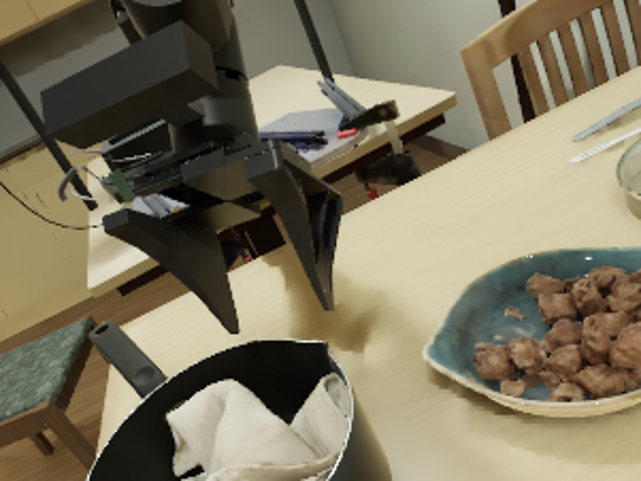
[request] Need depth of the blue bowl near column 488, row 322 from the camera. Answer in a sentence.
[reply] The blue bowl near column 488, row 322 sits about 47.5cm away.
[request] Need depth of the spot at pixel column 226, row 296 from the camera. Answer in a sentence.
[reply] The spot at pixel column 226, row 296 sits about 38.3cm away.
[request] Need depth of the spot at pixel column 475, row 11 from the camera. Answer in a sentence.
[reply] The spot at pixel column 475, row 11 sits about 201.5cm away.
